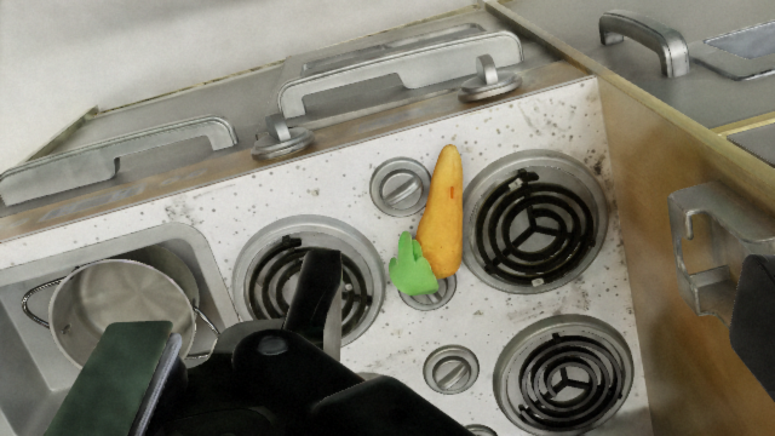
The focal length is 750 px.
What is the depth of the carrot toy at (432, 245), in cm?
64.5
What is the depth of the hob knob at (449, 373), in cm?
69.2
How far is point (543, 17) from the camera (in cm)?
91.9
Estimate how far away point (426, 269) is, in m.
0.624
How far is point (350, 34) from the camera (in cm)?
114.7
